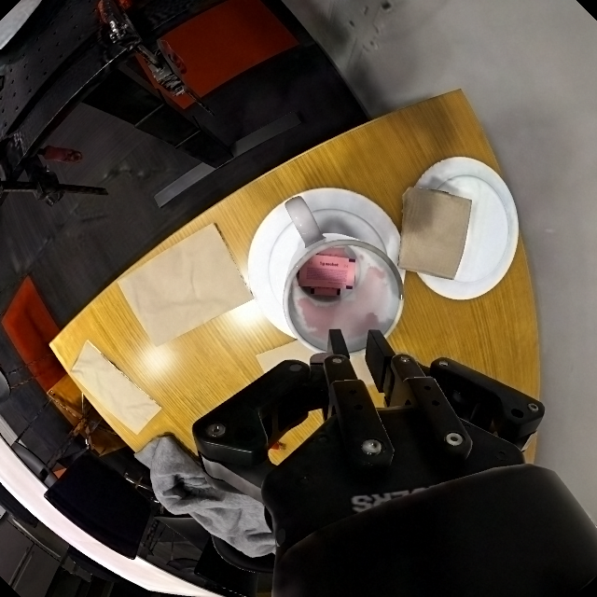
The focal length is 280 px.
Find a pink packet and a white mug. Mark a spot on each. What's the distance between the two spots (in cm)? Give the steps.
Pink packet: pixel (326, 265), depth ≈ 29.9 cm
White mug: pixel (315, 317), depth ≈ 26.6 cm
Difference in the image plane ≈ 5.6 cm
Depth difference = 29.9 − 26.6 = 3.3 cm
Total distance = √(difference in the image plane² + depth difference²) = √(5.6² + 3.3²) = 6.5 cm
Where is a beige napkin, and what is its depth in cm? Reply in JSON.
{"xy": [201, 267], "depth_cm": 32.1}
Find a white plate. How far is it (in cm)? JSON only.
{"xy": [499, 215], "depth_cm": 29.4}
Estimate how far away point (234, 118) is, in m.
0.927
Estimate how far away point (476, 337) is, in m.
0.357
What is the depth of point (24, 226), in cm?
100.1
